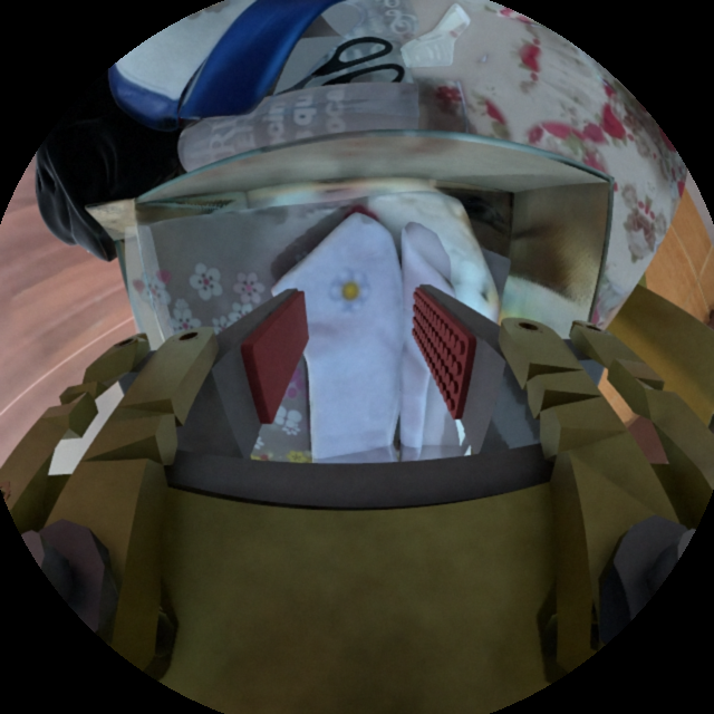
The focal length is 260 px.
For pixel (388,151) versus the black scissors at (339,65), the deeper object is the black scissors at (339,65).
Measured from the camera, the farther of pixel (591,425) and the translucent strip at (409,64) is the translucent strip at (409,64).
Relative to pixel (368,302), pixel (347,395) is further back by 2.7 cm.
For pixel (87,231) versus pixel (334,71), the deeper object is pixel (87,231).
